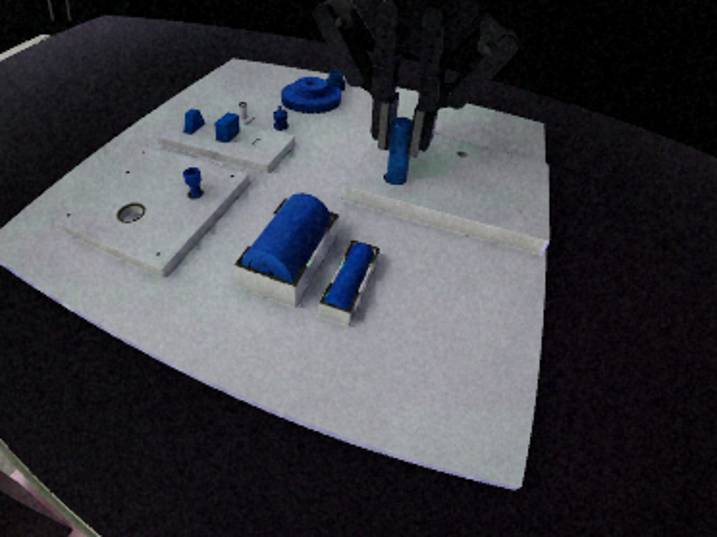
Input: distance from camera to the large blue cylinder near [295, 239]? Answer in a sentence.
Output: The camera sees the large blue cylinder near [295, 239] at a depth of 0.250m.
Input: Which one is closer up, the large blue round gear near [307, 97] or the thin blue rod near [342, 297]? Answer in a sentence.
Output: In this photo, of the large blue round gear near [307, 97] and the thin blue rod near [342, 297], the one closer to the camera is the thin blue rod.
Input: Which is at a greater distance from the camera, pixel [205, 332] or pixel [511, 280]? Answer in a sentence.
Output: Between pixel [205, 332] and pixel [511, 280], the object deeper in the scene is pixel [511, 280].
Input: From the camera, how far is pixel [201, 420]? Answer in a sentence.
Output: The camera is separated from pixel [201, 420] by 0.208m.
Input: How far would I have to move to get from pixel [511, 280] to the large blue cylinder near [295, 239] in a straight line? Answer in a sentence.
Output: The distance from pixel [511, 280] to the large blue cylinder near [295, 239] is 0.141m.
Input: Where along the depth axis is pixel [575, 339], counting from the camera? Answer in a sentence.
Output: The distance from the camera to pixel [575, 339] is 0.259m.
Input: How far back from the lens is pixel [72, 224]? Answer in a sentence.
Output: The z-distance from the camera to pixel [72, 224] is 0.270m.
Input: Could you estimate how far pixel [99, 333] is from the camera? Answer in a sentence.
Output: Pixel [99, 333] has a depth from the camera of 0.233m.
